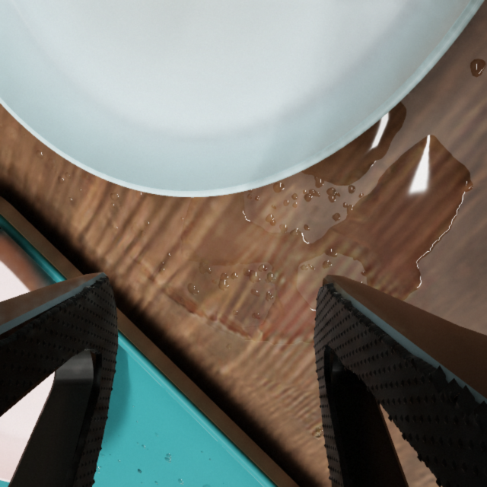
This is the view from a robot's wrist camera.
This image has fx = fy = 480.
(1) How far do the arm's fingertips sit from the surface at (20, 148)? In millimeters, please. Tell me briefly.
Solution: 160 mm from the fingertips.
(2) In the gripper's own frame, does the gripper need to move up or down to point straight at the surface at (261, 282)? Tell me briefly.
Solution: Move down.
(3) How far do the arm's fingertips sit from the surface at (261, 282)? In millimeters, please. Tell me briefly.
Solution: 93 mm from the fingertips.
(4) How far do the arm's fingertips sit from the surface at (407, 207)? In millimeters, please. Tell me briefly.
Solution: 82 mm from the fingertips.
